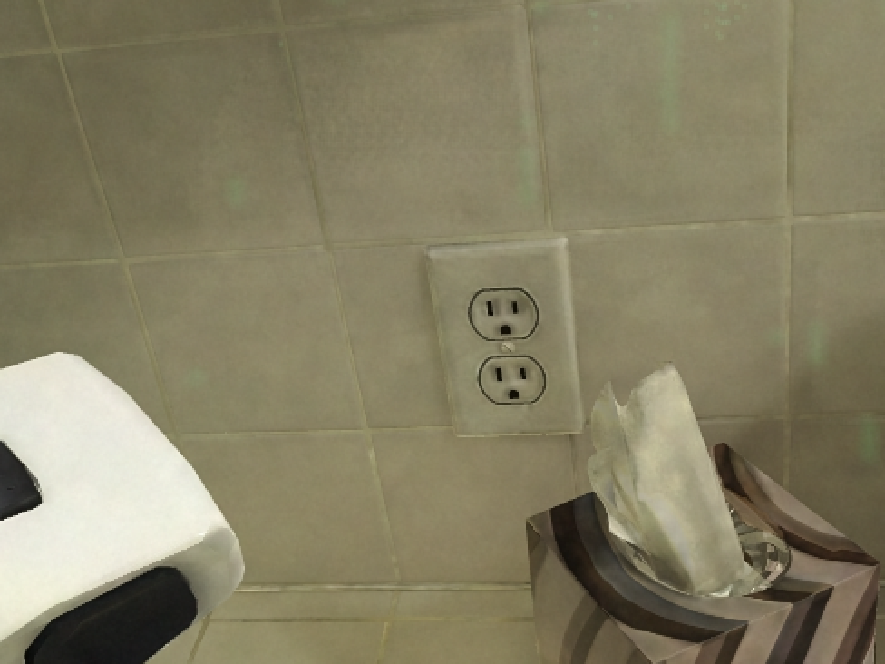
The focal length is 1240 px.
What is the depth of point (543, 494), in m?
0.683
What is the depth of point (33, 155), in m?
0.609
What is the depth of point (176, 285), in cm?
64.0
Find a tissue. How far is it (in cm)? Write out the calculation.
Position in the image: (639, 470)
Endpoints: (627, 404), (695, 595)
Span in the image = sqrt((695 - 627)**2 + (595 - 404)**2) = 203 px
Physical span ~ 8.3 cm
Depth = focal length * physical span / span in the image = 1240 * 8.3 / 203 = 50.7 cm
